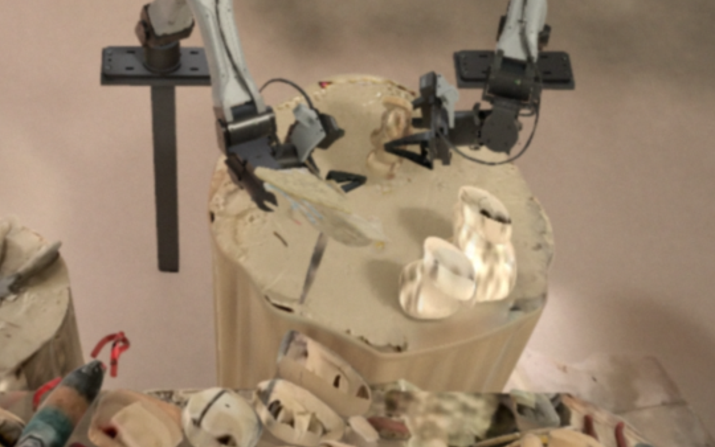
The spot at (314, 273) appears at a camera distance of 227 centimeters.
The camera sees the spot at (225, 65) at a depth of 229 centimeters.
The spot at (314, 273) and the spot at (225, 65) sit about 33 centimeters from each other.
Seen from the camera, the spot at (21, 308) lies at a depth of 241 centimeters.
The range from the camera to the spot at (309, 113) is 235 centimeters.
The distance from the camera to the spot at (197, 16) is 229 centimeters.
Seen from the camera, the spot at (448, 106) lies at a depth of 236 centimeters.
